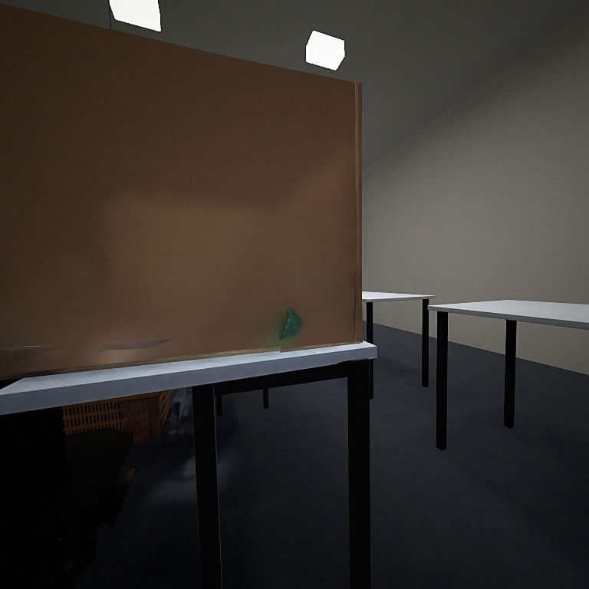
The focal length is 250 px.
Pick the farther one: the surface at <363, 376> or the surface at <93, 553>.

That's the surface at <93, 553>.

From the camera, how far is the surface at <31, 482>?

743 millimetres or so.

the depth at the surface at <25, 524>?

649 millimetres or so.

Which is nearer to the camera, would you say: the surface at <100, 514> or the surface at <445, 317>?

the surface at <100, 514>

Roughly how far is the surface at <100, 514> from the surface at <25, 524> in the actual scene?

The distance is about 205 millimetres.

What's the depth of the surface at <53, 424> in this frame?

Estimated at 812 millimetres.

